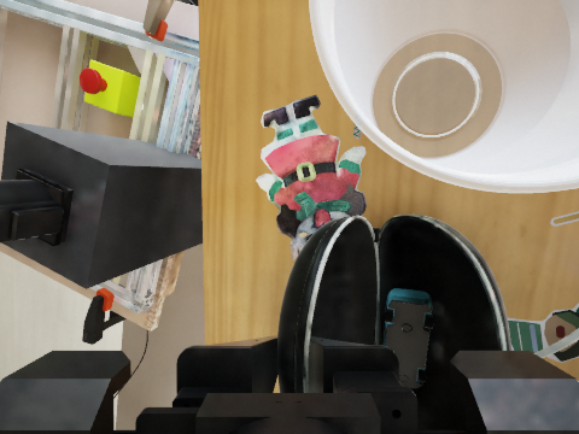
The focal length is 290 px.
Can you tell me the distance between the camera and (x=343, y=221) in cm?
16.0

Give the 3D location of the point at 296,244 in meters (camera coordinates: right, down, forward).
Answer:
(0.006, 0.022, 0.239)

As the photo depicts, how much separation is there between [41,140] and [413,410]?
0.39 meters

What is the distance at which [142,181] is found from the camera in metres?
0.33

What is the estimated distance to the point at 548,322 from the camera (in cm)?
19.4

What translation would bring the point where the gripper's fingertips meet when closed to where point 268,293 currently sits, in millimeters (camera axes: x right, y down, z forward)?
(-21, -11, 73)

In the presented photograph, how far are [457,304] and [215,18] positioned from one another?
27.3 cm

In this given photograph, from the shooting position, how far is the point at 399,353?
184mm

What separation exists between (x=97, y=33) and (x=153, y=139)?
0.19m

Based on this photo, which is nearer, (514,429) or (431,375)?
(514,429)

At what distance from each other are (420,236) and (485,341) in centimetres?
6.8

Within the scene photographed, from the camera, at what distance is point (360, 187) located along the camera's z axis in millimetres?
218

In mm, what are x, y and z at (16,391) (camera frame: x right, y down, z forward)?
(-81, 52, 88)

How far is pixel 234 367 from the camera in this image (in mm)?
111

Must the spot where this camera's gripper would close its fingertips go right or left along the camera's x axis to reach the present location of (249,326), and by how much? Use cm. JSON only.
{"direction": "left", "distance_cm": 3.9}

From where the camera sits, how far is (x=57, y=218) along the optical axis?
29.2cm

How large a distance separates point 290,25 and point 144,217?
270 mm

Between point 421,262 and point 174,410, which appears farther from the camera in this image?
point 421,262

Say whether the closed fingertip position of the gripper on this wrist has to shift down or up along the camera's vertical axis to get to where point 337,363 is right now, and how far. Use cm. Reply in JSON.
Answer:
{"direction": "up", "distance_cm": 2.2}

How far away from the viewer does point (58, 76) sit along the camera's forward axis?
1.721ft

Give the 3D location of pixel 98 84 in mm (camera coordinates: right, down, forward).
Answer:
(-297, -206, 458)

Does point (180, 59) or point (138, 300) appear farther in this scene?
point (138, 300)

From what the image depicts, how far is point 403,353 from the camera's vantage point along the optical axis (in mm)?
183

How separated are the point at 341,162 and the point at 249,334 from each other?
0.17 m

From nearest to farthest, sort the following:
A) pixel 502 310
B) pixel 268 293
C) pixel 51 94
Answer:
pixel 502 310, pixel 268 293, pixel 51 94

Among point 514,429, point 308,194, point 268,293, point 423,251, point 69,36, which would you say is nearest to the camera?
point 514,429

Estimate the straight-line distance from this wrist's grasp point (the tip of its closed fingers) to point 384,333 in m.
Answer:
0.06
